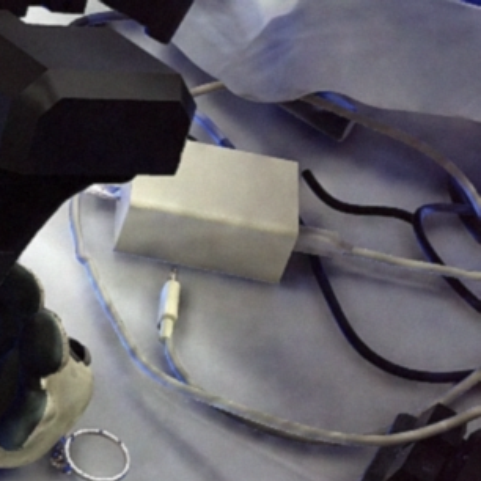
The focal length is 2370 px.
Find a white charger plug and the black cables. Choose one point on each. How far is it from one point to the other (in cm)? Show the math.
White charger plug: at (225, 214), depth ≈ 91.6 cm
Black cables: at (329, 296), depth ≈ 93.4 cm
Offset across the image ≈ 5.3 cm
Depth offset = 93.4 − 91.6 = 1.8 cm
Straight-line distance = √(offset across the image² + depth offset²) = √(5.3² + 1.8²) = 5.6 cm
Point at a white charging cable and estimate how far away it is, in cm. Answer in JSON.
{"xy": [398, 439], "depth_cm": 83.2}
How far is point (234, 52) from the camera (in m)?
0.99
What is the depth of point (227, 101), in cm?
100.7
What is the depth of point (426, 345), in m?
0.93
